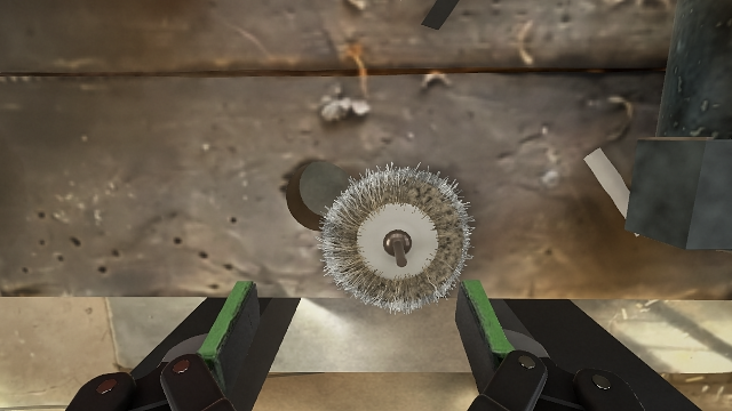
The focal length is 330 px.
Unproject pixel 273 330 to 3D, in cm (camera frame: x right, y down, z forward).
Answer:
(-19.4, 26.3, 70.1)

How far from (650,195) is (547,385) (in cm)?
10.6

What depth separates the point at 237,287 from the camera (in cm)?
13.7

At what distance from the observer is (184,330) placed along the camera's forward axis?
1.881 feet

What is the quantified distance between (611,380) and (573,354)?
0.52 metres

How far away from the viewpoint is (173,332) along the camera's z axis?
0.57m

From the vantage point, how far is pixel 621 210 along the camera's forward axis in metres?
0.22

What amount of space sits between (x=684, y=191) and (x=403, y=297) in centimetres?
15.3

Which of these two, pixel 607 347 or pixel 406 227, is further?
pixel 607 347

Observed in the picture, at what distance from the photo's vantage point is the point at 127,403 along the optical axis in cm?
9.3

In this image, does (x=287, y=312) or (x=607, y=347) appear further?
(x=287, y=312)

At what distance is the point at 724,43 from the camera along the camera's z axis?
13.6 cm

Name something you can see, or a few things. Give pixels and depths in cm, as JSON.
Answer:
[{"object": "white strip", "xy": [619, 187], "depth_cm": 21.6}, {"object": "round grey wire brush wheel", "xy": [423, 226], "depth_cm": 21.5}]

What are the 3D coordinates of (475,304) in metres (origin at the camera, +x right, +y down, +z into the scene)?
(0.042, 0.038, 0.127)

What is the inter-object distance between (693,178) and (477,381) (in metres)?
0.12

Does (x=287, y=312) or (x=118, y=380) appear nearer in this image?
(x=118, y=380)

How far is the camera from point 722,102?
0.452 feet

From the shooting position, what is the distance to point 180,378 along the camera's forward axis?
96 mm
